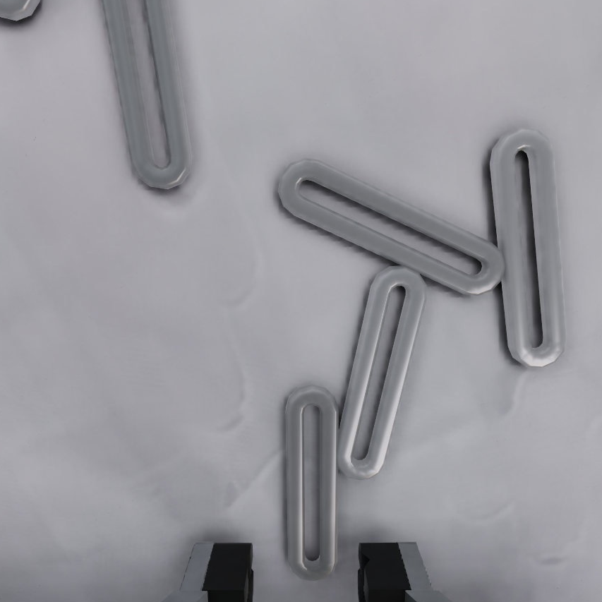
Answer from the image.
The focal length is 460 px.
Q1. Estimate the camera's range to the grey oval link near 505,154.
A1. roughly 106 millimetres

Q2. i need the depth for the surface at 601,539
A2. roughly 133 millimetres

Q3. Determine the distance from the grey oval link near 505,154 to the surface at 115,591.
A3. roughly 162 millimetres

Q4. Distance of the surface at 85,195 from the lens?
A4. roughly 112 millimetres

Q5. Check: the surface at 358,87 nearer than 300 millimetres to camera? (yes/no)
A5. yes

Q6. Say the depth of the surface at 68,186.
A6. roughly 112 millimetres

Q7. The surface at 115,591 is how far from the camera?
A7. roughly 137 millimetres

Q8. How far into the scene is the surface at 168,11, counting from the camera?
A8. roughly 100 millimetres

